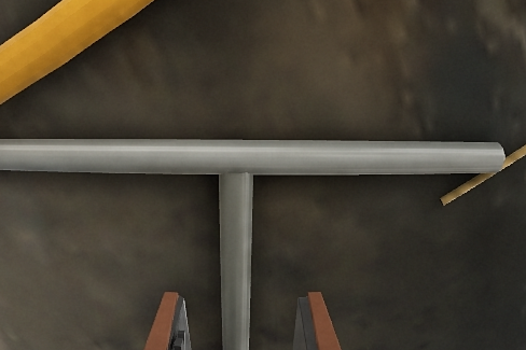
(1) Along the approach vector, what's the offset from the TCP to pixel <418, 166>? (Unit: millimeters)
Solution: 9 mm
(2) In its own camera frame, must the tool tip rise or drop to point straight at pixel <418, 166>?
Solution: Up
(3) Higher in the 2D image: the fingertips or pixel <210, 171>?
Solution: Pixel <210, 171>
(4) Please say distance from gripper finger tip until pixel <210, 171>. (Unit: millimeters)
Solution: 53 mm
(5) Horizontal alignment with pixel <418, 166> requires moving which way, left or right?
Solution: Right
